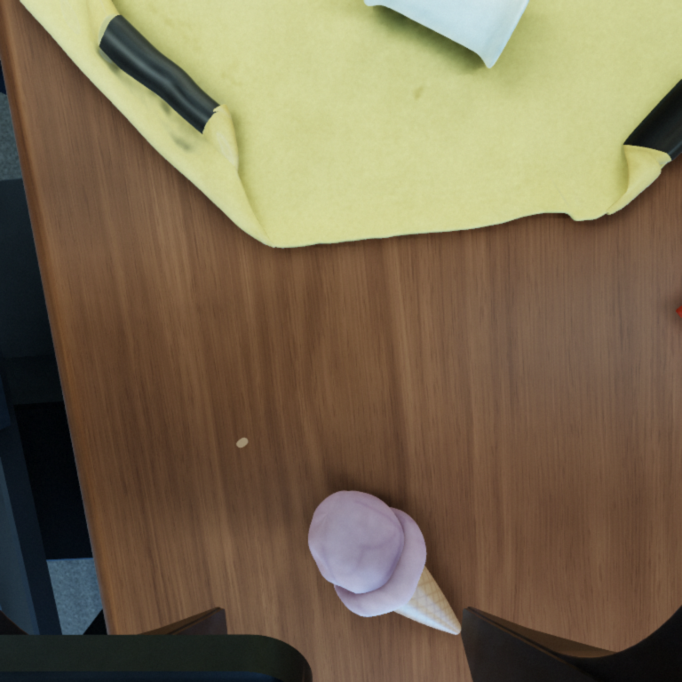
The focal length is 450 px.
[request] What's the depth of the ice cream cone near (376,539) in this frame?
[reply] Around 164 millimeters
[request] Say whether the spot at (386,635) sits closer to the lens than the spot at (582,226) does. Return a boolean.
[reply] False
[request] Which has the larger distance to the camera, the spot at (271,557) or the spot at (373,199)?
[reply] The spot at (271,557)
